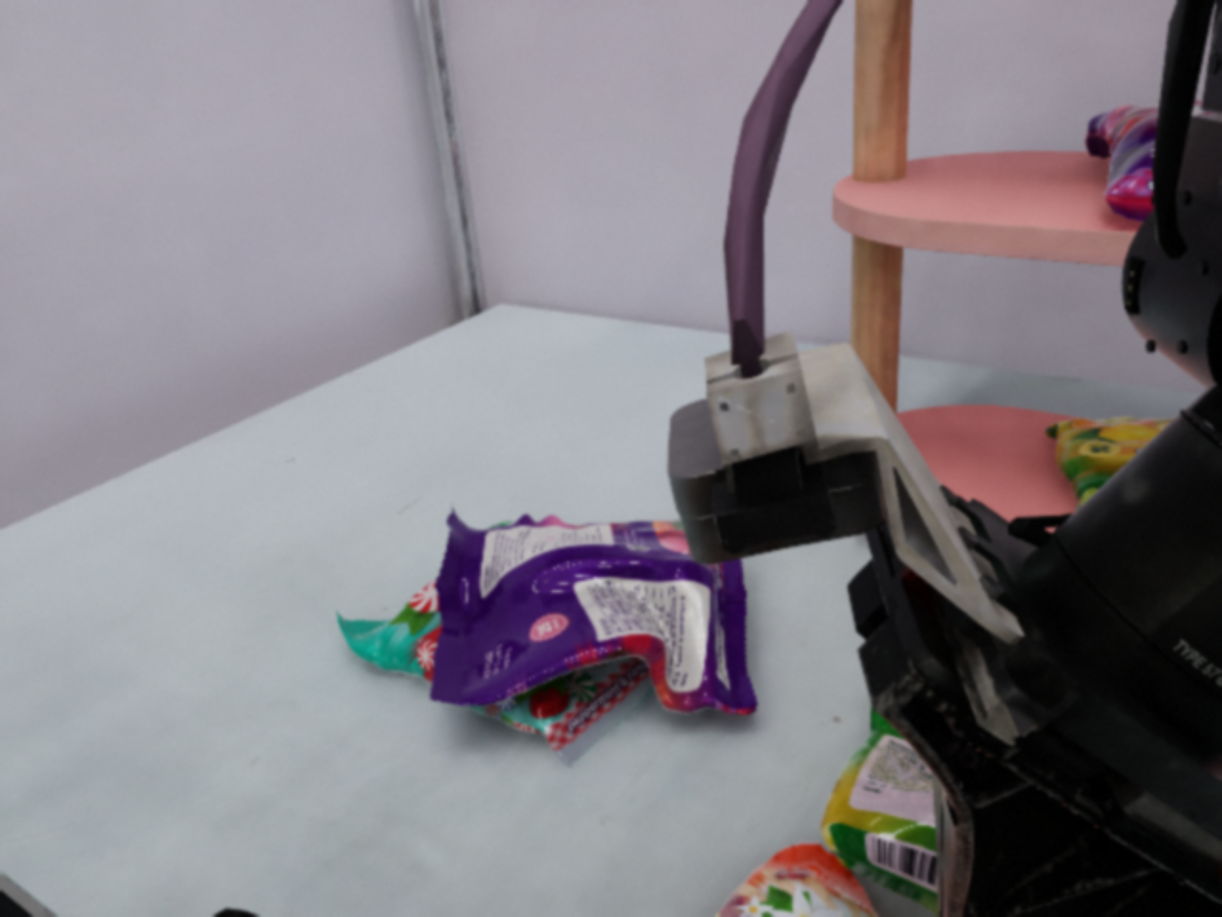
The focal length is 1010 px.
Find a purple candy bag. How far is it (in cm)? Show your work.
Pixel: (506, 598)
Edges: (439, 604), (746, 620)
Span in the image = sqrt((746 - 439)**2 + (620 - 604)**2) = 307 px
True span ~ 15.1 cm
Distance = focal length * true span / span in the image = 1010 * 15.1 / 307 = 49.7 cm
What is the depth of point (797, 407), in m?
0.179
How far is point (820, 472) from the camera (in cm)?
19.8
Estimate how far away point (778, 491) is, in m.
0.191
